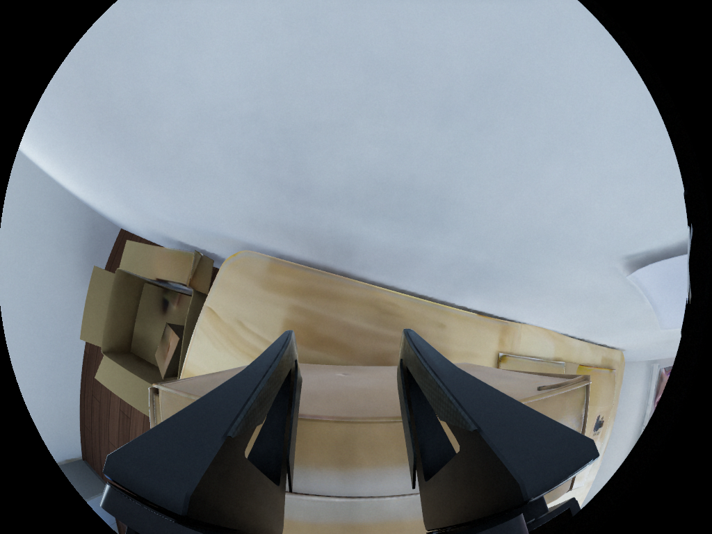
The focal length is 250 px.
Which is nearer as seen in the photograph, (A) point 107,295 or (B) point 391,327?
(B) point 391,327

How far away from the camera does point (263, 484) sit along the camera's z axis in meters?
0.045

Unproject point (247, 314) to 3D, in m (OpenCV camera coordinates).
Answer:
(-0.222, 0.098, 0.468)

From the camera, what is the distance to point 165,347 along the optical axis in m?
0.704

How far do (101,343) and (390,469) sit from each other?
4.203 ft

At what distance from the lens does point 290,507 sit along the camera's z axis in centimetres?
10.1

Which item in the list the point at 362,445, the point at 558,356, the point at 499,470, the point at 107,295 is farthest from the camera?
the point at 107,295

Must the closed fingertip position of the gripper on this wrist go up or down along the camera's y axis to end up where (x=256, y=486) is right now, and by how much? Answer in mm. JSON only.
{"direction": "down", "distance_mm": 24}

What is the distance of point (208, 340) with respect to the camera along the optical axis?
447 millimetres

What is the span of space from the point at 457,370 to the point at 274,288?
1.534 feet

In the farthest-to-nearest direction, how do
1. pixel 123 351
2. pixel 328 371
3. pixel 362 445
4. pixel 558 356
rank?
1. pixel 123 351
2. pixel 558 356
3. pixel 328 371
4. pixel 362 445

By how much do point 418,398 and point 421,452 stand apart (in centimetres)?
2.1

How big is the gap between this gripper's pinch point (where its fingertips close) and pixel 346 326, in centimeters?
38.3

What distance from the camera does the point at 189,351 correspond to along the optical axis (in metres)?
0.437

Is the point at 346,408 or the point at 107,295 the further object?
the point at 107,295

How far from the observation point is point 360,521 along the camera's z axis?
0.100 m

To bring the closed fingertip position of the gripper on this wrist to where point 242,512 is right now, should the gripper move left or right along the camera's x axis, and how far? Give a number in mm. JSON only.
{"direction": "left", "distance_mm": 21}

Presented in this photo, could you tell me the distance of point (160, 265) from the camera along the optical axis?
2.461 feet

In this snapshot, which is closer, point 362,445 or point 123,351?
point 362,445

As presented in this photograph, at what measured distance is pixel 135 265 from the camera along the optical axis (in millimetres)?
746

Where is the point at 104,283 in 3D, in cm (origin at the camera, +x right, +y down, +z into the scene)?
(-112.0, 7.3, 68.8)

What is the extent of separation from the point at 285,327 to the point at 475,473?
0.467 meters

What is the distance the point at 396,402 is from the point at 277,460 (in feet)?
0.387

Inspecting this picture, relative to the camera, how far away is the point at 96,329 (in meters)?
0.630

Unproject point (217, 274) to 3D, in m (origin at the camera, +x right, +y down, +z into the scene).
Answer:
(-0.306, 0.018, 0.489)

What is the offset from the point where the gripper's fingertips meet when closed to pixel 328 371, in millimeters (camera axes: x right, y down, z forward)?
(-34, 111, 218)

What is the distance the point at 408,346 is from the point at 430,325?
42.3cm
